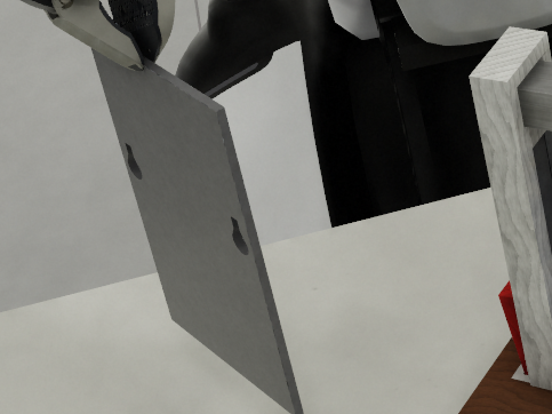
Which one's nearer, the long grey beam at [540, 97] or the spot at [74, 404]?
long grey beam at [540, 97]
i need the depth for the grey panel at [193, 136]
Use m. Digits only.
1.01
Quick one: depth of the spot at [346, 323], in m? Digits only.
1.21
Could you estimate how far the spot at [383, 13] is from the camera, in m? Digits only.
1.52
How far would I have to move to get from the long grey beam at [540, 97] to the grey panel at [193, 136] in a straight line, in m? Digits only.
0.16
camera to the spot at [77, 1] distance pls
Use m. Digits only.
1.00
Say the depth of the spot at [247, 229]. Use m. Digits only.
1.02
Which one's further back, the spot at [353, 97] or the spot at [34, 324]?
spot at [353, 97]
